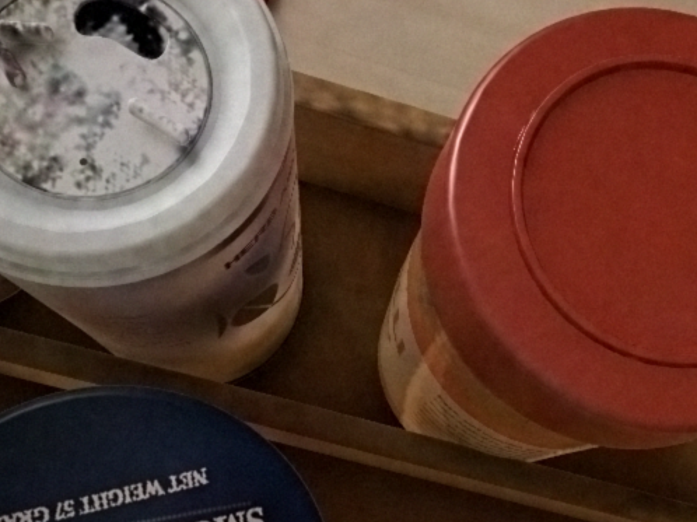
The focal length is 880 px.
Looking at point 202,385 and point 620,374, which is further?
point 202,385

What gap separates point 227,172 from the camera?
10.8 centimetres

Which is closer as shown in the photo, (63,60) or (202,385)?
(63,60)

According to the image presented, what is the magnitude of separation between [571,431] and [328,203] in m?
0.126

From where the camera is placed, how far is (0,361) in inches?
6.88

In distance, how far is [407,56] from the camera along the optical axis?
0.247m

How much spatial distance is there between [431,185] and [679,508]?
0.096 m

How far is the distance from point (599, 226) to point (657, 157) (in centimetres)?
1.2

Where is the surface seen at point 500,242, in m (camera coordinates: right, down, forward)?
(0.018, -0.002, 0.101)

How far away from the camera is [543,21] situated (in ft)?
0.826

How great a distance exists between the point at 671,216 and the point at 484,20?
16.1 centimetres

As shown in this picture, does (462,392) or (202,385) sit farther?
(202,385)

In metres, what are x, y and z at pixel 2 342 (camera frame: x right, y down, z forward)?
(-0.063, 0.015, 0.171)

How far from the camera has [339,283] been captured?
0.717 feet

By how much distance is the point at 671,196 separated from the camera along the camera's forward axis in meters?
0.104

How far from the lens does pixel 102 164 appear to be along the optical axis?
0.112 meters

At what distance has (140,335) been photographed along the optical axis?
0.473 ft
